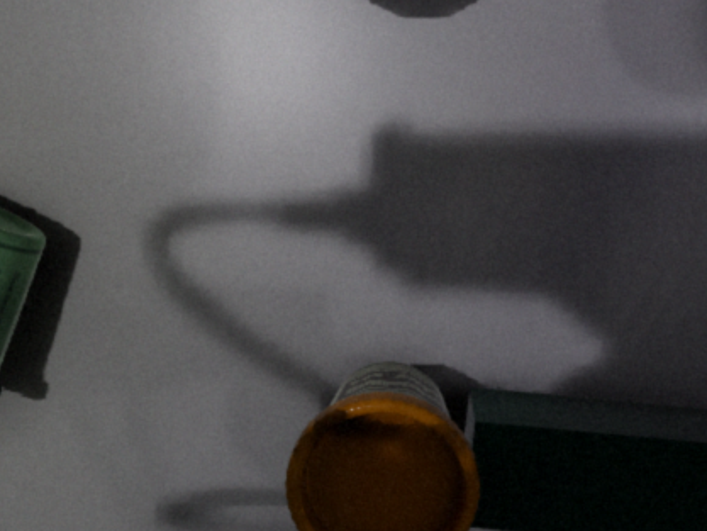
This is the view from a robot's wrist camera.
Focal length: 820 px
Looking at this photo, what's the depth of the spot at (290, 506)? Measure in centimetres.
21.2 cm
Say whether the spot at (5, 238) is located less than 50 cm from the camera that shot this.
yes
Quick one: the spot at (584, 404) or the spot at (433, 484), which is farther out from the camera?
the spot at (584, 404)
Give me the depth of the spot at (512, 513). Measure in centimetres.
23.2 cm
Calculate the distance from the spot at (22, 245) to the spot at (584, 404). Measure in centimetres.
17.3 cm
